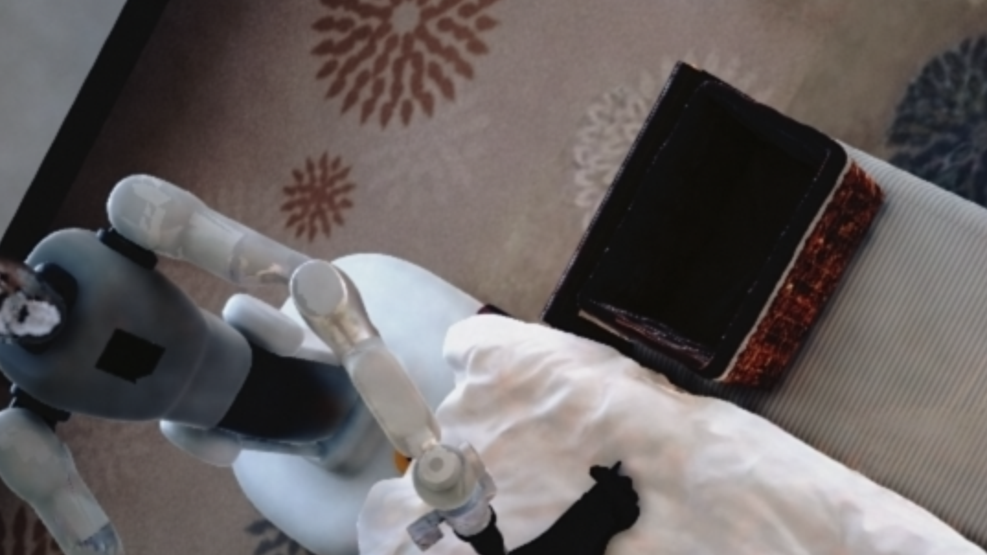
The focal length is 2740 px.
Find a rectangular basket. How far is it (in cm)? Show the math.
Location: (774, 230)
Edges: (669, 359), (801, 123)
Span in pixels = sqrt((801 - 669)^2 + (359 - 123)^2) = 270 px
Physical span: about 42.4 cm
Depth = focal length * physical span / span in pixels = 2740 * 42.4 / 270 = 430.3 cm
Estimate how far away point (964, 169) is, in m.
4.865
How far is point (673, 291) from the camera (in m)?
4.592
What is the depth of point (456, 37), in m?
5.548
